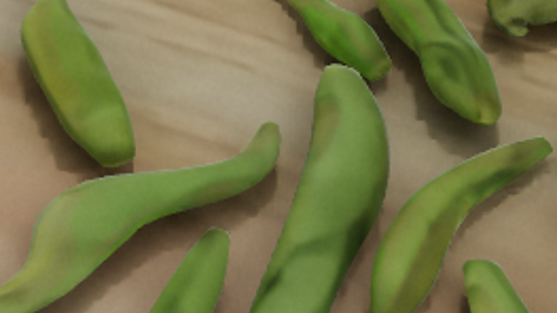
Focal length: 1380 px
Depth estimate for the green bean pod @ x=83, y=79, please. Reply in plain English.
From the lens, the green bean pod @ x=83, y=79 is about 0.256 m away.
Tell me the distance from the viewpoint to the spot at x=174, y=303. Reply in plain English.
From where the picture was taken, the spot at x=174, y=303 is about 0.223 m away.
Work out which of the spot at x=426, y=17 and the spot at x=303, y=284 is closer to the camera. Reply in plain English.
Measured from the camera, the closer of the spot at x=426, y=17 and the spot at x=303, y=284 is the spot at x=303, y=284.
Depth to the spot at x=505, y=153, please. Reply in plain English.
The distance from the camera to the spot at x=505, y=153 comes out to 0.262 m.
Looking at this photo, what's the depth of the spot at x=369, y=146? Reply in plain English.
The z-distance from the camera to the spot at x=369, y=146 is 0.256 m.
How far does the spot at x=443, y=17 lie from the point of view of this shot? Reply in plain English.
The spot at x=443, y=17 sits 0.284 m from the camera.
